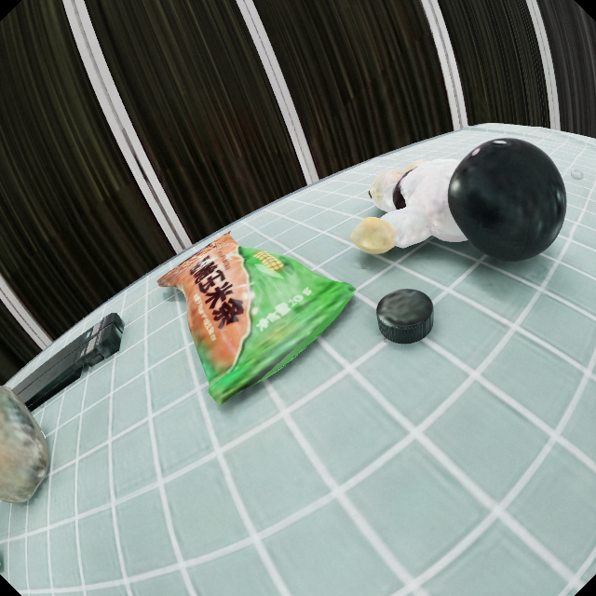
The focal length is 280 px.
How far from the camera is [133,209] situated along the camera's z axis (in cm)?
59.7

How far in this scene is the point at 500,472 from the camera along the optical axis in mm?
69

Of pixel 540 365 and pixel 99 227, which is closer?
pixel 540 365

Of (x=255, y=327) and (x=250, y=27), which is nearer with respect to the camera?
(x=255, y=327)

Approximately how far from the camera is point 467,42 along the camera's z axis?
1.608 ft

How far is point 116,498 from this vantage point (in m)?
0.103

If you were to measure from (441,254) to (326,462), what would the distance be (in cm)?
15.5

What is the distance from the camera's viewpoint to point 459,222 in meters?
0.144

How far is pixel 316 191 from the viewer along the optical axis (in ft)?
1.265

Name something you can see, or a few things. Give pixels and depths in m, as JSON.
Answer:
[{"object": "small black cap", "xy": [399, 318], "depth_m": 0.132}, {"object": "black folded stand", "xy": [58, 365], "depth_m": 0.213}, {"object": "plush doll", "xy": [458, 196], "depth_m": 0.133}]

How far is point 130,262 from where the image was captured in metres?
0.647

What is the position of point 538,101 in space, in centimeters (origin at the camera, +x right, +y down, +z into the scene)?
(94.3, -76.8, 60.6)

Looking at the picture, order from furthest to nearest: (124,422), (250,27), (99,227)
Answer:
(250,27) > (99,227) > (124,422)

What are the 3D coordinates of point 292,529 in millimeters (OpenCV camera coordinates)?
(-2, 87, 80)

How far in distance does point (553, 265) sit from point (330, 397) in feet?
0.554

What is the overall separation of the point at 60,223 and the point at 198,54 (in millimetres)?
617

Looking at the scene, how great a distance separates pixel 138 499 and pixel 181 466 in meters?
0.034

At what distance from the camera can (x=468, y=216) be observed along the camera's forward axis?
13.0 cm
